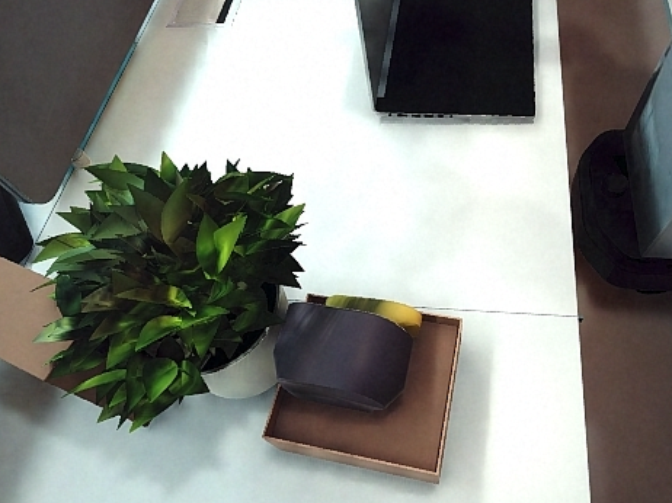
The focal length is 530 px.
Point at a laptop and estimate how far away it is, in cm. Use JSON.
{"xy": [457, 32], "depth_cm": 83.1}
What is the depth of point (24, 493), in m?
0.549
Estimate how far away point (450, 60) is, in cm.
80.1
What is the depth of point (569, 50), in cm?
189.0
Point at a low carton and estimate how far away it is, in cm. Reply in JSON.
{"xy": [422, 473], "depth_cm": 47.2}
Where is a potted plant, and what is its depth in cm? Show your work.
Location: (218, 308)
Edges: (154, 418), (178, 168)
Size in the image = √((178 - 154)² + (418 - 168)²) = 251 px
Real size ≈ 19.3 cm
Distance from the camera = focal length · real size / size in the image = 530 · 19.3 / 251 = 40.8 cm
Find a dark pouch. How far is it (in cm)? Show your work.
Location: (332, 364)
Edges: (276, 344), (408, 370)
Size in the image = √((408 - 276)² + (370 - 344)²) = 135 px
Real size ≈ 12.2 cm
Distance from the camera = focal length · real size / size in the image = 530 · 12.2 / 135 = 47.9 cm
